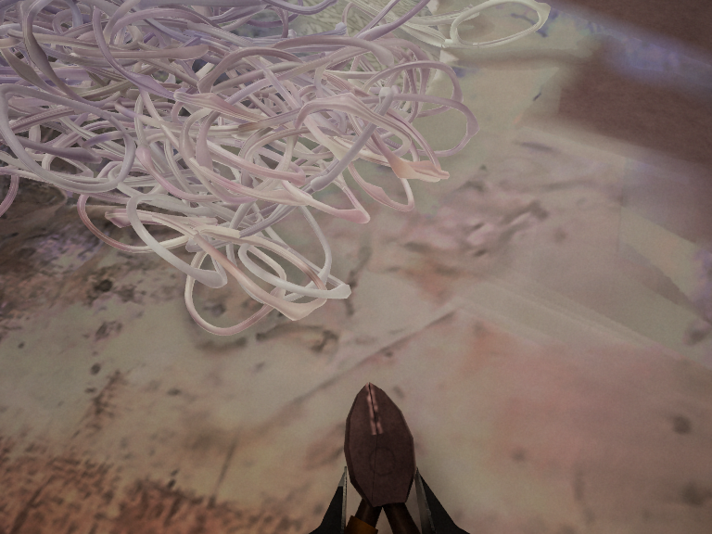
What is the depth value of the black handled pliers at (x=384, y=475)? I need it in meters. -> It's 0.125 m away.
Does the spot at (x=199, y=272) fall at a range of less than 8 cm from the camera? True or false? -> False.
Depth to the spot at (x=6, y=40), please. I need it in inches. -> Estimated at 7.6 in.
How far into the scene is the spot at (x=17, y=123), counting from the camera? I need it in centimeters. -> Roughly 20.2 cm.
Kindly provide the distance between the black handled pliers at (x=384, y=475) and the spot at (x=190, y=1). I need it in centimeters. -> Estimated: 22.3 cm.
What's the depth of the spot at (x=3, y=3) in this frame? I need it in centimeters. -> I'd estimate 19.8 cm.
